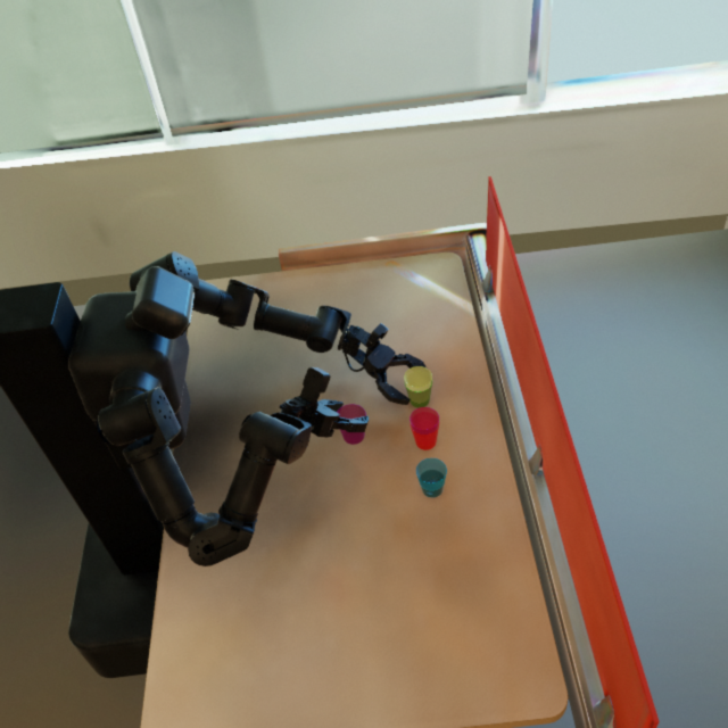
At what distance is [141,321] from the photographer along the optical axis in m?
1.67

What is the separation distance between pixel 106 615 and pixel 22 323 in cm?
103.7

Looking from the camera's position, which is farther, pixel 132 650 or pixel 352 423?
pixel 132 650

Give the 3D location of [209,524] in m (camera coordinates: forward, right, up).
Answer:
(1.685, -0.325, -0.339)

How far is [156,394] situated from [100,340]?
0.21 meters

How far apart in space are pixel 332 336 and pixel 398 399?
26.4cm

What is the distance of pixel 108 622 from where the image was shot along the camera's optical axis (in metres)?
2.31

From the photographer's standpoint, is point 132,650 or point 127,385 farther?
point 132,650

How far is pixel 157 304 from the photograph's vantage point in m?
1.66

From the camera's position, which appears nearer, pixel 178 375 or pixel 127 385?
pixel 127 385

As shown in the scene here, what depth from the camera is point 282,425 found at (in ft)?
5.49

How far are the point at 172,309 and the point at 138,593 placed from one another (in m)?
1.08

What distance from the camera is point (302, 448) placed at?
1.70 meters

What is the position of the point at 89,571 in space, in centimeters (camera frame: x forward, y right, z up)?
(243.3, -83.6, -63.2)

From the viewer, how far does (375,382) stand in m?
2.21

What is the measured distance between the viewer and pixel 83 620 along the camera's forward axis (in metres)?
2.32

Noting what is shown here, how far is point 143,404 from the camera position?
5.303ft

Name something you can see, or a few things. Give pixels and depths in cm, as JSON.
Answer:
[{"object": "blue plastic cup", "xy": [425, 473], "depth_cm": 202.8}, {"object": "yellow plastic cup", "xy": [423, 380], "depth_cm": 222.6}, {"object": "pink plastic cup", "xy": [429, 422], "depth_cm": 212.8}]
